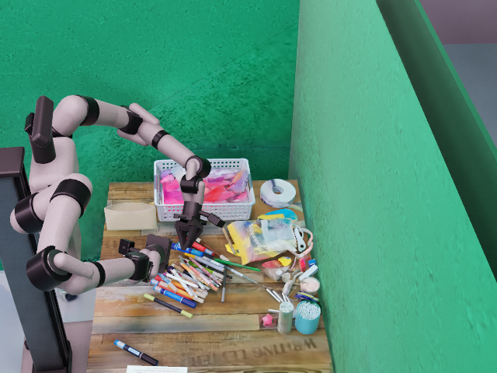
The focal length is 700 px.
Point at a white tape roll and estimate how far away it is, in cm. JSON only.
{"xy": [265, 189], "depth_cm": 247.0}
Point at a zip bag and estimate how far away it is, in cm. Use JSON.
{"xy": [268, 242], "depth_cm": 224.9}
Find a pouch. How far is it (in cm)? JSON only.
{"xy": [123, 214], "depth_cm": 228.5}
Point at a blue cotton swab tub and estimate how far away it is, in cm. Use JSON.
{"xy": [307, 322], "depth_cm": 200.9}
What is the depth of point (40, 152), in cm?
183.9
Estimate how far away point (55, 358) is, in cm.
243.8
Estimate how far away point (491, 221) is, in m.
1.039
